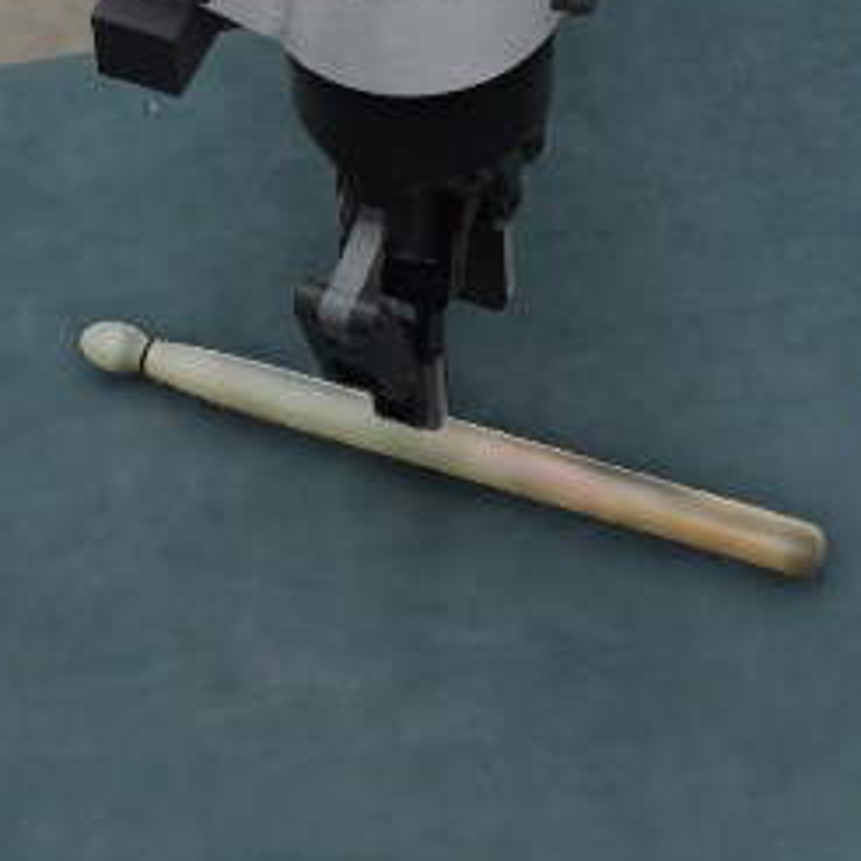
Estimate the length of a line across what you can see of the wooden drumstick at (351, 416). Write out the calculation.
Actual size ≈ 24.2 cm
Edges: (80, 337), (821, 555)
Apparent size = √((821 − 80)² + (555 − 337)²) = 772 px
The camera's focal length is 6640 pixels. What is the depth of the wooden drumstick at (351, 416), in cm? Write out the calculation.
Depth = focal length × actual size ÷ apparent size = 6640 × 24.2 ÷ 772 = 208.1 cm
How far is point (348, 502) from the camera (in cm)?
201.6
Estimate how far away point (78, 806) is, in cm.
194.6
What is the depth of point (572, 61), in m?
2.13
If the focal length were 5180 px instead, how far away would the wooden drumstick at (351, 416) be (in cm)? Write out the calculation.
Depth = focal length × actual size ÷ apparent size = 5180 × 24.2 ÷ 772 = 162.4 cm
